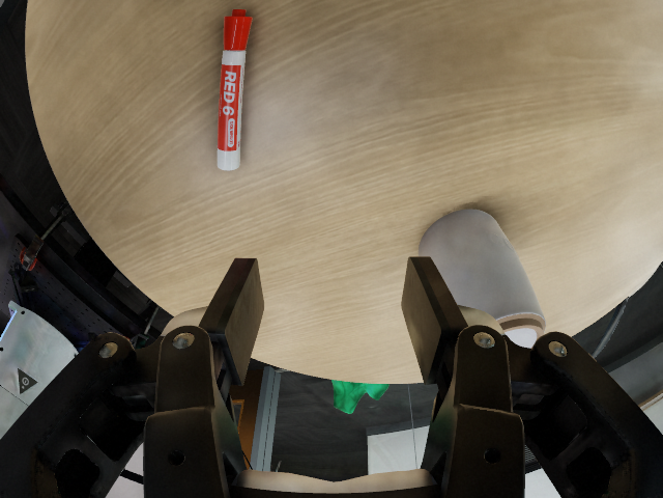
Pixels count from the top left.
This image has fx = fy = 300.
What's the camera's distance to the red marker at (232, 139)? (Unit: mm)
201 mm

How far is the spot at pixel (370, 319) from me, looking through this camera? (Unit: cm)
36.2 cm

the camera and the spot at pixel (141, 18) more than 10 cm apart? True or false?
true

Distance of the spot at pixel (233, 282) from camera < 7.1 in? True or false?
true

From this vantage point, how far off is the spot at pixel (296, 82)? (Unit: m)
0.189 m

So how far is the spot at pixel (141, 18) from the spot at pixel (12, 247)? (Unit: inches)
15.9 in

